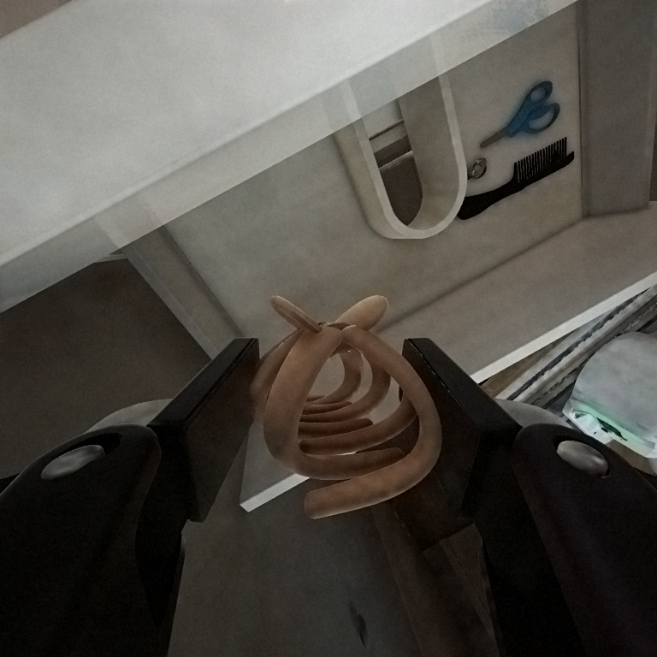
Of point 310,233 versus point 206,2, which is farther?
point 310,233

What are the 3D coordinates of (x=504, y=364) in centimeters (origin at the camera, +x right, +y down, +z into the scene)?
(20.0, 4.1, 27.4)

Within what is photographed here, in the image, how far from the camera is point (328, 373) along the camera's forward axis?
1.314 ft

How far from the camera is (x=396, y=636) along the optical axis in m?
0.521

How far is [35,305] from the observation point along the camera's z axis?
185 mm

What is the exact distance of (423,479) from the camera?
1605 millimetres

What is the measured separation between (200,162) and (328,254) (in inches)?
11.15

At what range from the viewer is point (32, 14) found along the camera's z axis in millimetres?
115

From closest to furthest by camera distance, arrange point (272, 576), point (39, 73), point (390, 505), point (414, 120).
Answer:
point (39, 73) < point (272, 576) < point (414, 120) < point (390, 505)

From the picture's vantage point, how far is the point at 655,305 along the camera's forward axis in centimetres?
35.6

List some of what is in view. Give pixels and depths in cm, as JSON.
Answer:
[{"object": "black comb", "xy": [558, 150], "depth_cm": 38.9}, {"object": "blue scissors", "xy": [512, 128], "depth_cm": 35.9}]

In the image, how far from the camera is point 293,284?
0.382 m

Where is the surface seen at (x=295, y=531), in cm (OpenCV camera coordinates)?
(-4.9, 30.5, 36.2)

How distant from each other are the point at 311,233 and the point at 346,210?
63 millimetres

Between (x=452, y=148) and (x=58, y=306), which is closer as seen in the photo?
(x=58, y=306)

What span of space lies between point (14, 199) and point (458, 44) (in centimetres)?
21.6

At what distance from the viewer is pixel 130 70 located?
0.085 m

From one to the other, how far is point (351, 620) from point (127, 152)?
24.06 inches
